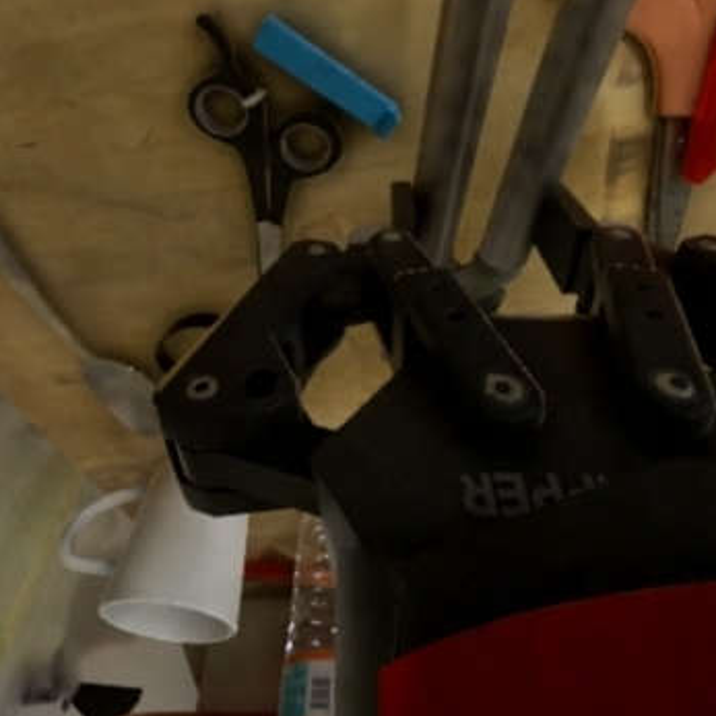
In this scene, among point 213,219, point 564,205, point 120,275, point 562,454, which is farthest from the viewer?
point 120,275

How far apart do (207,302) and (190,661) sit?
0.51 m

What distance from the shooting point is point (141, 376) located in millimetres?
307

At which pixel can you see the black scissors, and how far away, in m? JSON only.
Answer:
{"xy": [265, 197], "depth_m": 0.208}

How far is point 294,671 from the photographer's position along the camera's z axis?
374 mm

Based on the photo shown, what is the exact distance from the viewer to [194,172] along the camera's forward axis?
206 millimetres

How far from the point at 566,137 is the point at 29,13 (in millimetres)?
188

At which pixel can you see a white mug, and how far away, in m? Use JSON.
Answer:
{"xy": [190, 576], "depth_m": 0.322}

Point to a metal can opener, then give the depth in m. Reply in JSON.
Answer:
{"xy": [525, 192], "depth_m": 0.140}

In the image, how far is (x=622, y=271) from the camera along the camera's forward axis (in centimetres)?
9.9

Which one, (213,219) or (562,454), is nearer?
(562,454)

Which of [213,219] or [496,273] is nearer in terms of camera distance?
[496,273]

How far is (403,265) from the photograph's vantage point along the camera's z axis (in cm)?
11.1

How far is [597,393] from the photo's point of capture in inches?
3.33

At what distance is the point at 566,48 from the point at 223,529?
329mm

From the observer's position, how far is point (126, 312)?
276 millimetres

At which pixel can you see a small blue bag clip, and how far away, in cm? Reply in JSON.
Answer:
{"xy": [341, 79], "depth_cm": 16.4}

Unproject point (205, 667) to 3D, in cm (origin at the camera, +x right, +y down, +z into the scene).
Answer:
(-16.0, 30.5, 60.8)

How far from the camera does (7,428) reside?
1625mm

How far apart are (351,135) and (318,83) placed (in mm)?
29

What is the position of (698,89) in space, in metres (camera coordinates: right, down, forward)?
(0.125, -0.100, 0.165)
